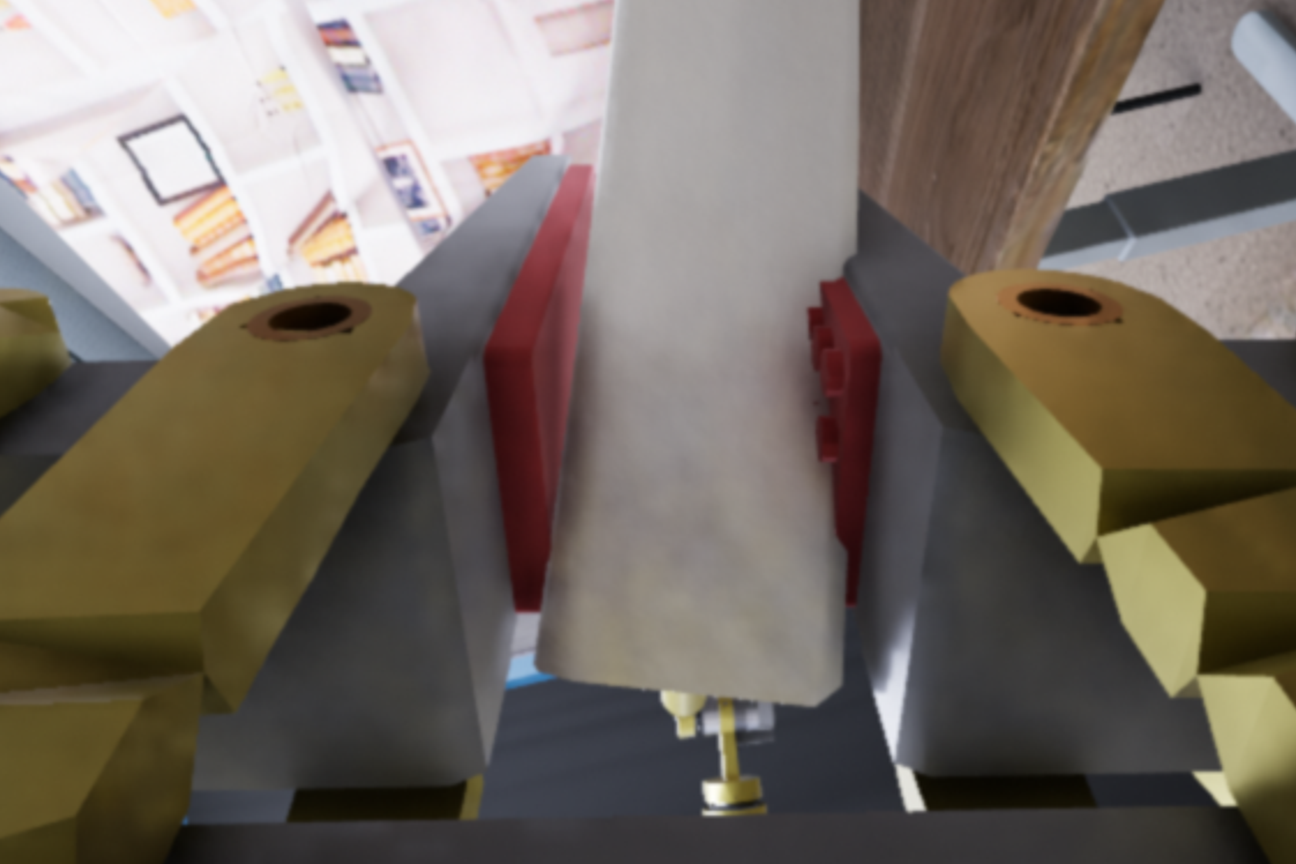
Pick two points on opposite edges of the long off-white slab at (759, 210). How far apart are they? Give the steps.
Actual size ≈ 2.1 cm
Opposite edges: (593, 193), (856, 221)
Size in pixels = √((856 - 593)² + (221 - 193)²) = 264 px
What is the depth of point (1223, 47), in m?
1.361
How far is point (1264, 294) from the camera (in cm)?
139.8
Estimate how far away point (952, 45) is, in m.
0.373
